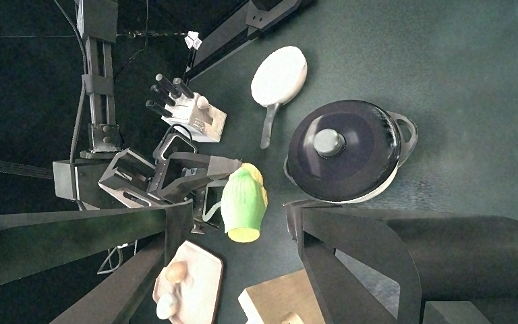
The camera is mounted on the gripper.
In this camera frame, the fingers aim at the white pan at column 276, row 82 once they move up.
Of the black-handled knife at column 164, row 113 and the white pot at column 404, row 119, the one with less distance to the fingertips is the white pot.
The gap between the jaw tips and the cookware at column 344, row 133 is about 0.150 m.
Relative to where the gripper currently aims, the pale egg at column 162, row 312 lies 0.176 m left and 0.302 m down.
The TCP must translate sideways to align with the white pan, by 0.048 m right.
To grasp the spot at column 400, row 177, the jaws have to slide right.
In the camera picture, the vertical way to aim at the spot at column 479, row 113 is up.
Compared with the fingertips, the spot at column 456, row 165 sits off to the side by 0.211 m right.
